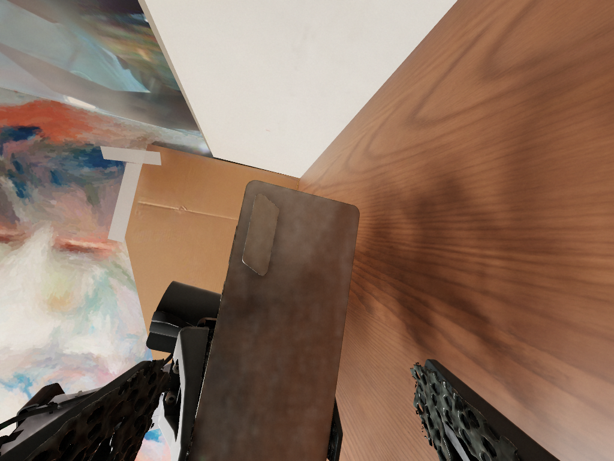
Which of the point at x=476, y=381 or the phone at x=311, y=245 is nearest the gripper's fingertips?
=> the phone
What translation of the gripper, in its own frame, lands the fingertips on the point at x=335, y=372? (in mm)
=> right: 23 mm, down: 49 mm, forward: 34 mm
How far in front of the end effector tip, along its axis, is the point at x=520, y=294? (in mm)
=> about 57 mm
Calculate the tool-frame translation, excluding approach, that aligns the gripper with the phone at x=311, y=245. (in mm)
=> right: 9 mm, up: 19 mm
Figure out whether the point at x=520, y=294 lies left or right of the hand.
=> right
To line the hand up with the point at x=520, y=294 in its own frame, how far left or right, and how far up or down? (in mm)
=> right: 139 mm, down: 11 mm
